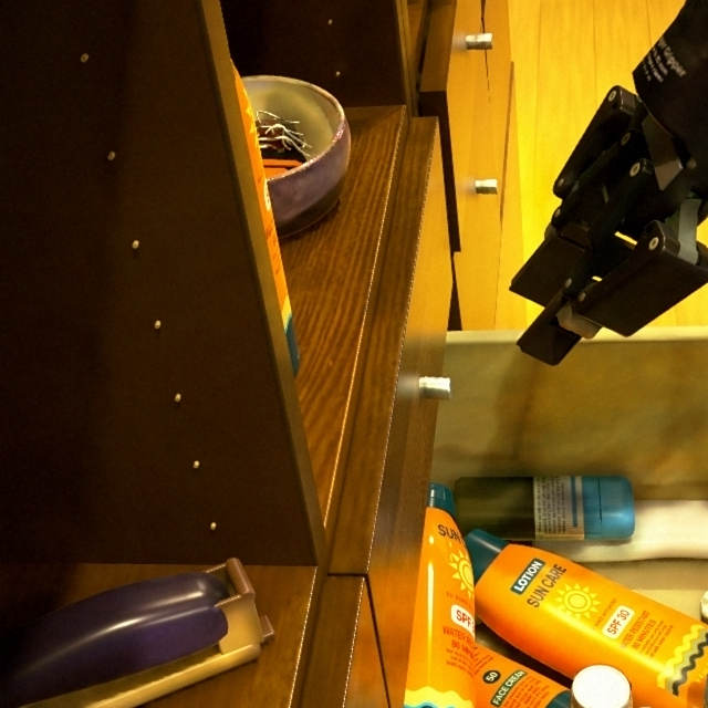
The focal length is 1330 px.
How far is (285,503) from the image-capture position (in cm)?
48.4

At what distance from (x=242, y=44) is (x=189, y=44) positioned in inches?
15.82

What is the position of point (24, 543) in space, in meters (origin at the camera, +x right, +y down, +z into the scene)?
(-0.128, 0.074, 0.517)

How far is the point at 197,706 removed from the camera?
46.2 centimetres

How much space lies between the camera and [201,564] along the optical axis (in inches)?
20.17

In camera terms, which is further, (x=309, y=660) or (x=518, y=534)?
(x=518, y=534)

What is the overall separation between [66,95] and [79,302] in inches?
3.02

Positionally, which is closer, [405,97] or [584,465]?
[405,97]

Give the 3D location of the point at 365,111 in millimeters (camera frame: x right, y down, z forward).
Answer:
(7, -140, 769)

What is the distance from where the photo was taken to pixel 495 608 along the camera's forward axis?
0.825 metres

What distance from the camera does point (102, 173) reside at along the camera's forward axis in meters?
0.400

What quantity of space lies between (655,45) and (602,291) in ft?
0.341

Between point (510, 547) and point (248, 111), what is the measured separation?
0.435 meters

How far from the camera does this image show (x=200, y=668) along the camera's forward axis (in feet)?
1.524

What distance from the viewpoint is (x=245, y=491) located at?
483 mm

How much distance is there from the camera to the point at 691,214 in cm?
54.9

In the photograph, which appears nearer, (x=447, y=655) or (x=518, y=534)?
(x=447, y=655)
